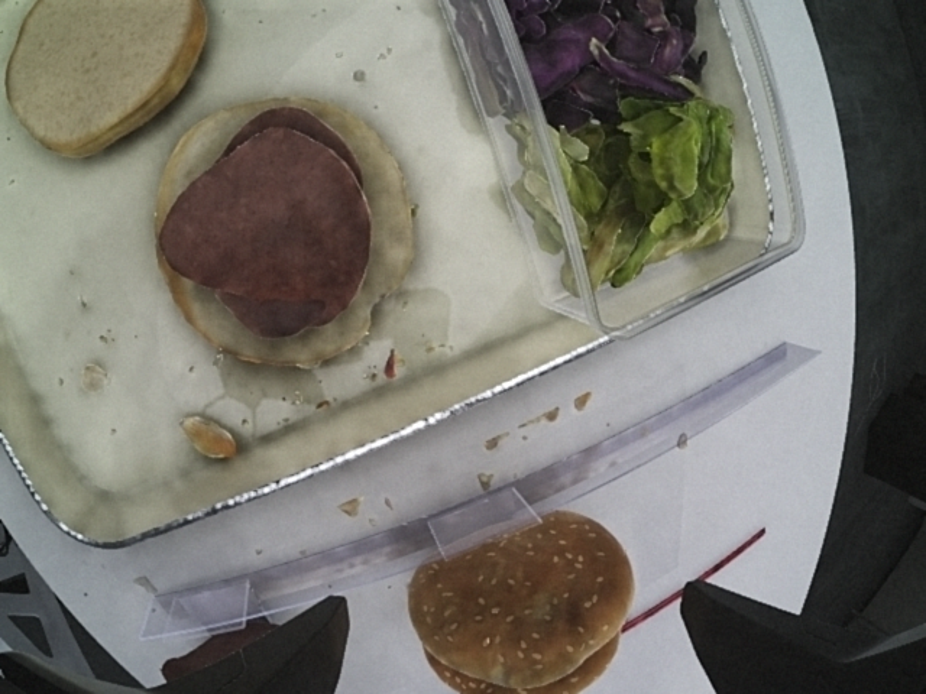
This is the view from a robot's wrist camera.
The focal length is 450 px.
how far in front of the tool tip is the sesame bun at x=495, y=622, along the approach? 3.2 cm
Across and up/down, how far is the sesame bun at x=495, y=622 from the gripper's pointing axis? Left by 0.4 cm, down by 2.7 cm
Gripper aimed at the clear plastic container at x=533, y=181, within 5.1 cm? Nope
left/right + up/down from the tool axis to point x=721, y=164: Right by 8.9 cm, up by 13.6 cm
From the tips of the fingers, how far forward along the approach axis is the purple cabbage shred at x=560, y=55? 6.0 cm
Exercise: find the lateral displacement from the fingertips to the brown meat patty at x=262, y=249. Left by 7.4 cm
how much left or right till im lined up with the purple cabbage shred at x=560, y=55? Right by 2.3 cm
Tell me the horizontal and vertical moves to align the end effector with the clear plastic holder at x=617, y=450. Right by 5.9 cm, up by 1.1 cm
